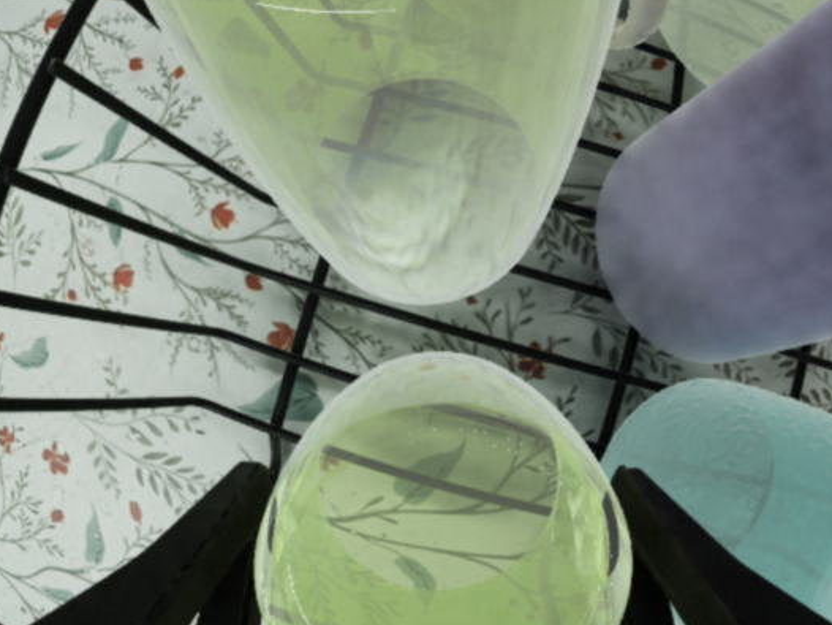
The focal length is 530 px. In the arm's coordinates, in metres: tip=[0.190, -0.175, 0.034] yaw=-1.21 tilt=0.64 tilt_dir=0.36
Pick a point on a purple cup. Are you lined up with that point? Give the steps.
Purple cup: at (764, 223)
Where the gripper would land if it went straight down: (438, 424)
Gap right in the picture ≈ 0.062 m
Gap up in the picture ≈ 0.053 m
Picture right, in the arm's axes = (cos(yaw), sin(yaw)) = (cos(-1.21), sin(-1.21)) = (0.353, -0.936)
Picture up, in the arm's axes = (-sin(yaw), cos(yaw)) = (0.936, 0.353)
Move = gap right * picture right + gap up * picture up = 0.062 * (0.353, -0.936) + 0.053 * (0.936, 0.353) = (0.071, -0.039) m
Target = tip + move = (0.190, -0.175) + (0.071, -0.039) = (0.261, -0.214) m
Distance to move = sqrt(0.071^2 + (-0.039)^2) = 0.081 m
Lined up (within 0.02 m)? 0.081 >= 0.02, so no
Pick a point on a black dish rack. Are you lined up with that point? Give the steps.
Black dish rack: at (76, 21)
Where the gripper would land if it went straight down: (438, 424)
Gap right in the picture ≈ -0.082 m
Gap up in the picture ≈ 0.095 m
Picture right, in the arm's axes = (cos(yaw), sin(yaw)) = (cos(-1.21), sin(-1.21)) = (0.353, -0.936)
Picture up, in the arm's axes = (-sin(yaw), cos(yaw)) = (0.936, 0.353)
Move = gap right * picture right + gap up * picture up = -0.082 * (0.353, -0.936) + 0.095 * (0.936, 0.353) = (0.060, 0.110) m
Target = tip + move = (0.190, -0.175) + (0.060, 0.110) = (0.250, -0.065) m
Distance to move = sqrt(0.060^2 + 0.110^2) = 0.125 m
Lined up (within 0.02 m)? 0.125 >= 0.02, so no
